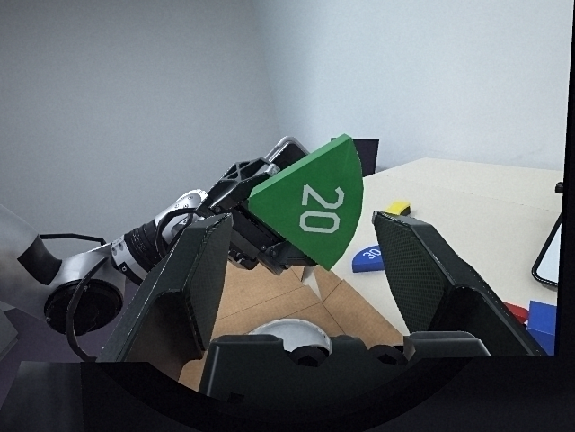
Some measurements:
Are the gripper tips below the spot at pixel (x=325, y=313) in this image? no
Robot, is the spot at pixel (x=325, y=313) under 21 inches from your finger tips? yes
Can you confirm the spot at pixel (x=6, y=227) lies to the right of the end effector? no
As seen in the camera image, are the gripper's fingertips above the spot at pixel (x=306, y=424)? yes
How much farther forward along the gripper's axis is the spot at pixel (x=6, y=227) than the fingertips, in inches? 3.8 inches
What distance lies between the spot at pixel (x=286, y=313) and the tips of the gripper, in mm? 280 millimetres
